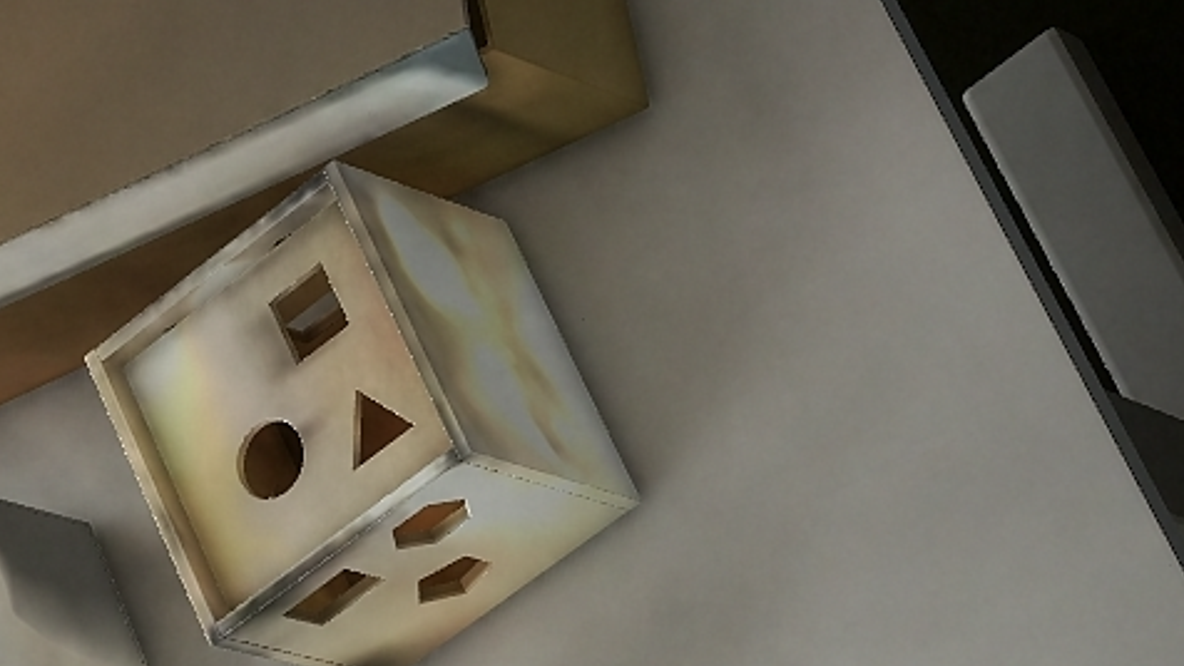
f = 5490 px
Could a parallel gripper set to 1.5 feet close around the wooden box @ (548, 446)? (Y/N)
Y
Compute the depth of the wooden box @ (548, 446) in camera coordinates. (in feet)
Measured from the camera, the wooden box @ (548, 446) is 7.5 feet away.
